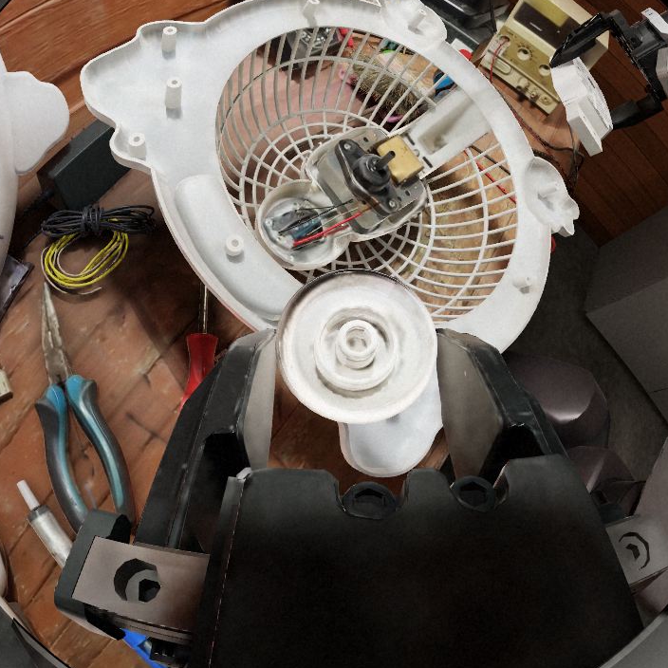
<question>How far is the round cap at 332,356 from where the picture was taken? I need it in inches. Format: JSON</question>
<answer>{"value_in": 4.4}</answer>
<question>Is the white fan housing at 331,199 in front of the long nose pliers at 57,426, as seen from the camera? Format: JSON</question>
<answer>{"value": false}</answer>
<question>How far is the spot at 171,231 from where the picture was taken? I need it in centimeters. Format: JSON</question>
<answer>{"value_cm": 13.7}</answer>
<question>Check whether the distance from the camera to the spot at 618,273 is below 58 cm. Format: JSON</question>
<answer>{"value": false}</answer>
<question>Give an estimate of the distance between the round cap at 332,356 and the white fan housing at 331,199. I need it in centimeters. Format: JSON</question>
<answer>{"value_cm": 17.7}</answer>
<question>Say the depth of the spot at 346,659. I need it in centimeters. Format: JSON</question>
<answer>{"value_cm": 2.0}</answer>
